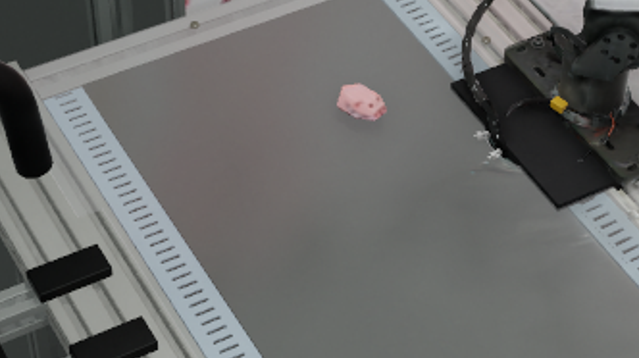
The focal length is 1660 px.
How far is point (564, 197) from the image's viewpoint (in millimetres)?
1461

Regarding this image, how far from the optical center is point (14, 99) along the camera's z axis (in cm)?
115.8

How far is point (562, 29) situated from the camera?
151.8cm

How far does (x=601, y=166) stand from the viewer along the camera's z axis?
58.59 inches

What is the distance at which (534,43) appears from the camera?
1.584m

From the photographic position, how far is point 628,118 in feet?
4.983

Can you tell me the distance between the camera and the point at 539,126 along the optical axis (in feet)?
4.999
